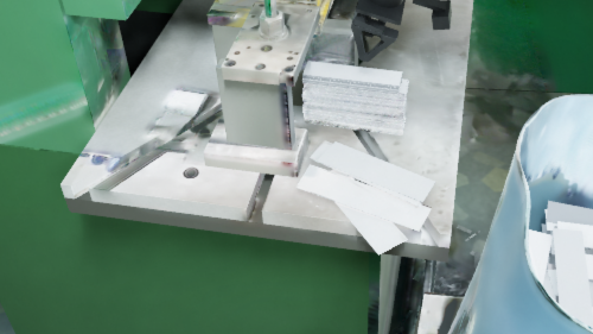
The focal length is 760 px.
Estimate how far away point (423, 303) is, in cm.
115.6
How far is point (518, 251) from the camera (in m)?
0.728
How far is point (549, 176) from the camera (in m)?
0.989
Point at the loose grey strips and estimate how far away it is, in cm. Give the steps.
Pixel: (345, 155)
Edge pixels: (326, 151), (429, 192)
Size in pixels = √((429 - 326)² + (192 - 151)²) = 111 px
Actual size ≈ 17.6 cm
Distance = focal length × actual size / size in pixels = 760 × 17.6 / 111 = 120.5 cm
